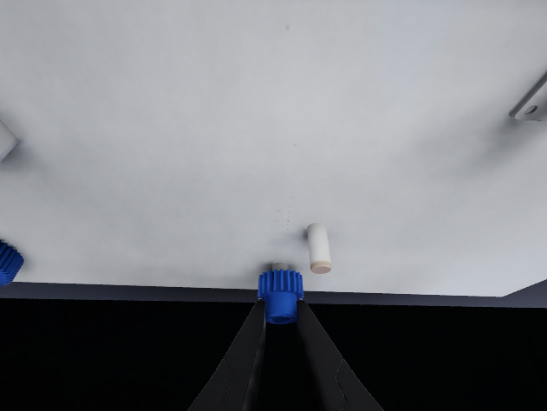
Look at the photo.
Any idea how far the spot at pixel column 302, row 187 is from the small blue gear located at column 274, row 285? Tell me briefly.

5.4 cm or so.

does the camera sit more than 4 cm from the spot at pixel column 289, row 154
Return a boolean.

true

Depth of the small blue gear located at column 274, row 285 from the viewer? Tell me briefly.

Somewhere near 11.7 cm.

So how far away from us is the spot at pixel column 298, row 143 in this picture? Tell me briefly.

The depth is 7.0 cm.

